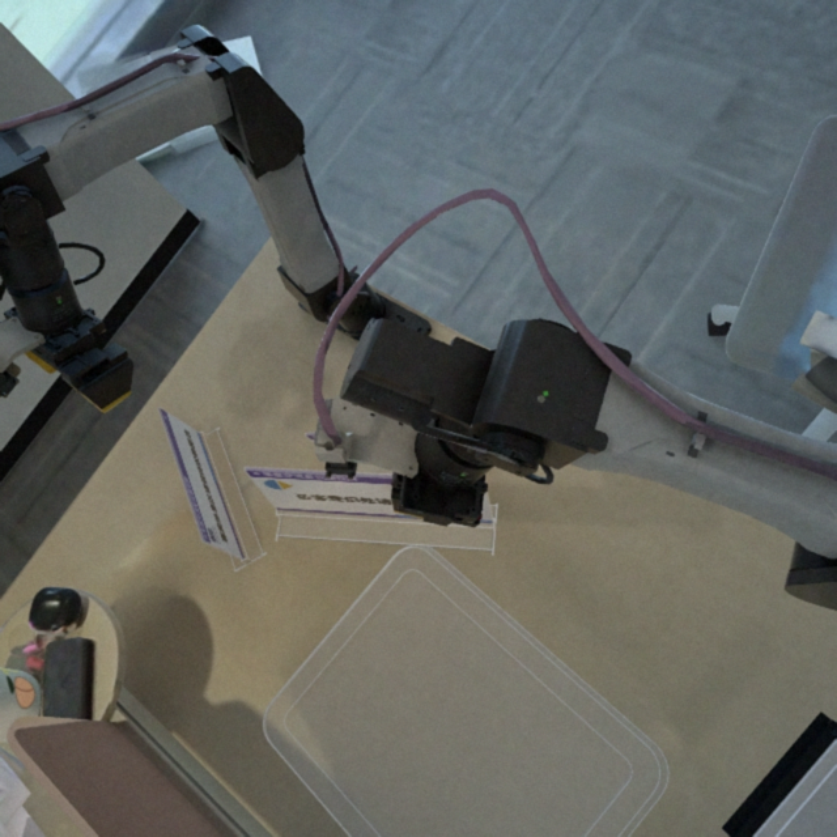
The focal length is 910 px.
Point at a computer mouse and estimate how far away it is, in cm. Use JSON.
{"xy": [49, 616], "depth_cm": 101.6}
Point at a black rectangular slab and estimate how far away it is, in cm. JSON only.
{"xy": [72, 697], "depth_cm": 97.2}
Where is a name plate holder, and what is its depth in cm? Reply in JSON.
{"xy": [226, 500], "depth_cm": 119.4}
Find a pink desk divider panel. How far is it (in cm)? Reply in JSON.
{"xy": [92, 774], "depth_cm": 84.5}
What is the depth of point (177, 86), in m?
0.814
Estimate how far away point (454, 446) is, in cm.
61.3
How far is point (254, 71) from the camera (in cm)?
82.5
